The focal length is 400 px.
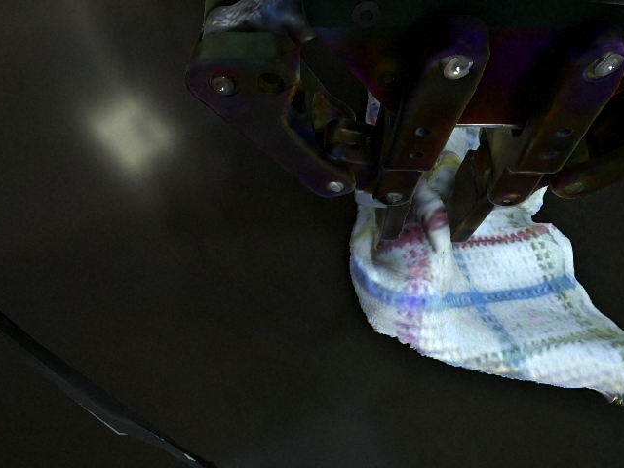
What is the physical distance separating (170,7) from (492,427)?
302mm

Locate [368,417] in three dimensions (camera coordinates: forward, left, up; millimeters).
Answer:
(167, -23, -76)

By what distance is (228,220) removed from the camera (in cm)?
20.3

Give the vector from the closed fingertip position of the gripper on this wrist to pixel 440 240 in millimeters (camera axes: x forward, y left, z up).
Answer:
(-12, -3, -9)

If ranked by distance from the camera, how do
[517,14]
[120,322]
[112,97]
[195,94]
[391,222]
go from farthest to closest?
[112,97]
[120,322]
[391,222]
[195,94]
[517,14]

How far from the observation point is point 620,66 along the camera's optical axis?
0.070 m

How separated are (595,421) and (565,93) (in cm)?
16.6

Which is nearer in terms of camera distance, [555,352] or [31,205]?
[555,352]

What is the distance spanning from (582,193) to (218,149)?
170 millimetres

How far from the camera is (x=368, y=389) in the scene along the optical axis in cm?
17.2

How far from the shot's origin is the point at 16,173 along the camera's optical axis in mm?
205

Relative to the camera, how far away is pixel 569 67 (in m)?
0.070

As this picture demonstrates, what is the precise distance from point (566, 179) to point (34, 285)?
0.683 ft

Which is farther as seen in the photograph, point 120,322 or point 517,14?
point 120,322

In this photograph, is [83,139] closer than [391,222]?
No

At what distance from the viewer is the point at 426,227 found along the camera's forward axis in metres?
0.158

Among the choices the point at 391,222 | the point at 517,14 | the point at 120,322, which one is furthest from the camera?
the point at 120,322

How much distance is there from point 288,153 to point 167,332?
10.9 centimetres

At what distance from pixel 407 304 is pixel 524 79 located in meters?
0.099

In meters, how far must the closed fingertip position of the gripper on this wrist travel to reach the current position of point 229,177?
0.103

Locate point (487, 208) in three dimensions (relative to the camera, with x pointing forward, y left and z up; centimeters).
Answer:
(13.7, -6.1, 0.9)

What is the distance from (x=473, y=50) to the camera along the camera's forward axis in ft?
0.216

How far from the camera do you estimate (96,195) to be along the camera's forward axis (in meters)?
0.203

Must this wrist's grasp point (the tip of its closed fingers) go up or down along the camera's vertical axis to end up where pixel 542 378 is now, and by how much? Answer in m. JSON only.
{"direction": "down", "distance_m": 0.067}

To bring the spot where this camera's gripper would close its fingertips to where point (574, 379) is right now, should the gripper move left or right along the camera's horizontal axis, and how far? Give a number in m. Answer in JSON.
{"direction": "right", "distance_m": 0.062}

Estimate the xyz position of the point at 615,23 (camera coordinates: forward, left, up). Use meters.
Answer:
(0.069, -0.054, 0.037)

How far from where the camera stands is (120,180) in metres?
0.208
